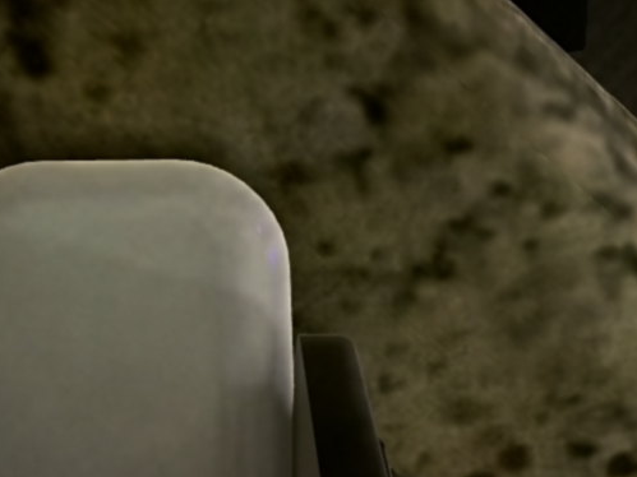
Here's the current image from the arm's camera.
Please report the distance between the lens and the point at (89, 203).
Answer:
The point at (89, 203) sits 135mm from the camera.
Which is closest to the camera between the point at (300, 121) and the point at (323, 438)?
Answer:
Measured from the camera, the closer of the point at (300, 121) and the point at (323, 438) is the point at (323, 438).
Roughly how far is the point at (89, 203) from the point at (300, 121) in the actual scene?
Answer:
The segment joining the point at (89, 203) and the point at (300, 121) has a length of 38mm.
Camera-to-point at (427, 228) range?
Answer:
The distance between the lens and the point at (427, 228) is 170mm.
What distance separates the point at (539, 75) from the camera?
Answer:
In camera coordinates, the point at (539, 75) has a depth of 167mm.
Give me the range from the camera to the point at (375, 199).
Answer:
The range from the camera to the point at (375, 199) is 167mm.
